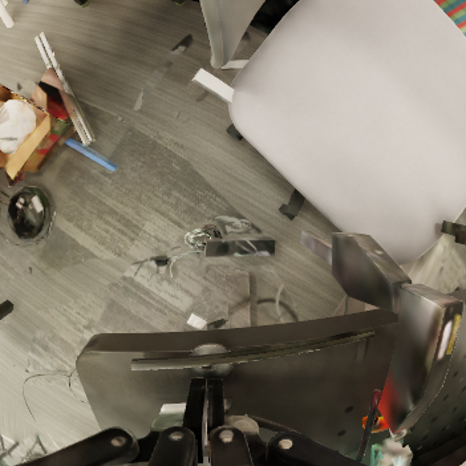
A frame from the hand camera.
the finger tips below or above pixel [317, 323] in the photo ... below
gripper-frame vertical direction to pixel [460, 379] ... down
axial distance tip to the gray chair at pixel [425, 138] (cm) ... 20.5
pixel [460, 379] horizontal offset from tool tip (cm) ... right: 19.5
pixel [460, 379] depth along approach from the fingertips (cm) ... 1.4
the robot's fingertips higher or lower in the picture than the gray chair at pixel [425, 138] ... lower
